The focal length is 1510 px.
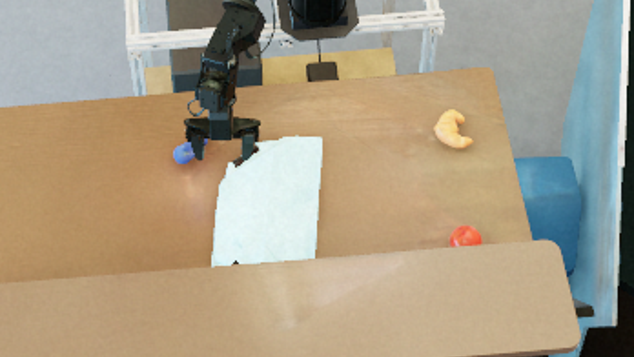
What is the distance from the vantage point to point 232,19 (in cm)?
194.0

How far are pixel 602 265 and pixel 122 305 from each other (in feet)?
2.324

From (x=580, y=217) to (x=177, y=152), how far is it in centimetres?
70.5

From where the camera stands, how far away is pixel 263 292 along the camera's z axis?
1953mm

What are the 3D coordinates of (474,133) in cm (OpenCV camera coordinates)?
(23.4, -6.6, 225.3)

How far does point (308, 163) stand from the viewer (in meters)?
2.210

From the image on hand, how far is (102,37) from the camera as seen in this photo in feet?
10.736

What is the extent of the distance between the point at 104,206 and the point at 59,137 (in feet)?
0.473

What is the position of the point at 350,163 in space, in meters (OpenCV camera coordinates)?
(0.049, -0.023, 2.221)

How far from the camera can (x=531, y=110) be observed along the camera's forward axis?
10.419 feet

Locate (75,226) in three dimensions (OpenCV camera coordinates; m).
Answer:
(-0.343, 0.069, 2.154)

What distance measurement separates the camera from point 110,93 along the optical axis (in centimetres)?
318.7

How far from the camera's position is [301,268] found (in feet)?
6.476

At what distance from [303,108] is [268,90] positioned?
63mm

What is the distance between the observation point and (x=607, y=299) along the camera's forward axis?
208.9cm

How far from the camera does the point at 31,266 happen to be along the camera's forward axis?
211.6cm

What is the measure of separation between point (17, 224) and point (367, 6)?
1.367 m

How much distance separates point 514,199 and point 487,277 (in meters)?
0.249
